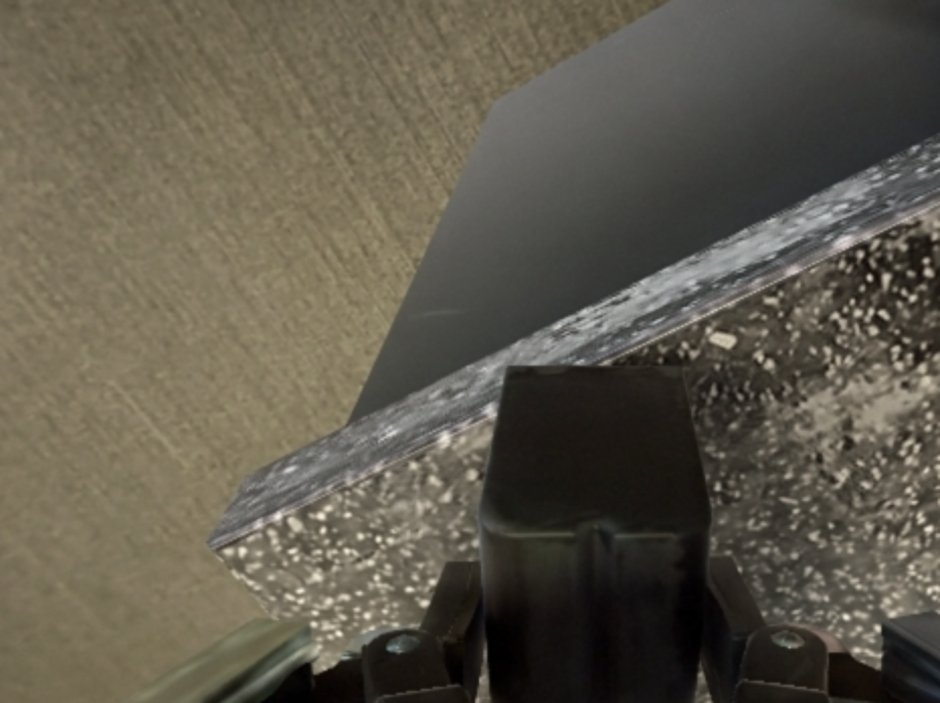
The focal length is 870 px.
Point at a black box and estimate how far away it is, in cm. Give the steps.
Position in the image: (556, 493)
Endpoints: (481, 570), (707, 570)
Size in pixels = 707 - 481 = 226 px
Real size: about 3.7 cm
Distance from the camera = focal length * real size / size in pixels = 870 * 3.7 / 226 = 14.2 cm
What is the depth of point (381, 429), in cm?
23.4
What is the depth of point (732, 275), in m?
0.203
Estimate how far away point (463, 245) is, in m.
0.432
